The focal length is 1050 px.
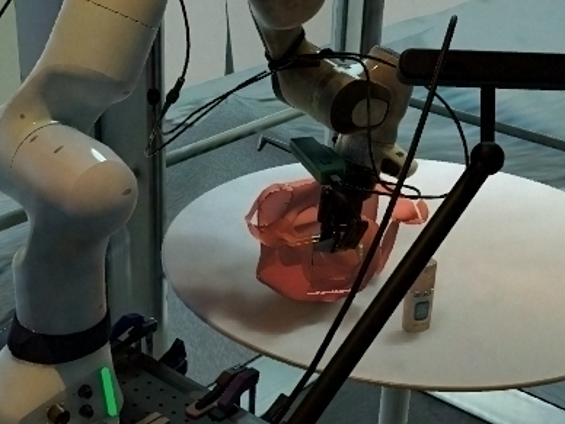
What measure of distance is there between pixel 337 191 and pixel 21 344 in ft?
1.93

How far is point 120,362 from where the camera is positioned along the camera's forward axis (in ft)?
5.02

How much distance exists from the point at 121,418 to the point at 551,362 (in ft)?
2.13

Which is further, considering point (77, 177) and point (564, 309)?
point (564, 309)

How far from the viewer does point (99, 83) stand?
1.18 meters

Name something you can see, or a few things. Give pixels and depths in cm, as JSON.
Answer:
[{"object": "white cylindrical container", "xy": [420, 302], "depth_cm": 162.9}]

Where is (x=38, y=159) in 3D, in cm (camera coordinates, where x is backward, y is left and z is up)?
(-116.4, 26.9, 5.8)

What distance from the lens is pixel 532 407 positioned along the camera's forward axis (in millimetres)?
3274

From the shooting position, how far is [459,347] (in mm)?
1617

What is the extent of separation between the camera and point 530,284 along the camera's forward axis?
1.81m

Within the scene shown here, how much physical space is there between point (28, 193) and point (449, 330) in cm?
76.4

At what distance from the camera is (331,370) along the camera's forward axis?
0.94m

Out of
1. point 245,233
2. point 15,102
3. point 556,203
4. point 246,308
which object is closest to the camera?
point 15,102

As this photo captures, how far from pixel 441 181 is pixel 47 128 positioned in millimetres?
1187

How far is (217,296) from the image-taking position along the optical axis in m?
1.74

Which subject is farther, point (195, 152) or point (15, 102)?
point (195, 152)

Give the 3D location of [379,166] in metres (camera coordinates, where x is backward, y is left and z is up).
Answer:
(-1.632, -0.149, 0.069)

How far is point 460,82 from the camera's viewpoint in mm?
1023
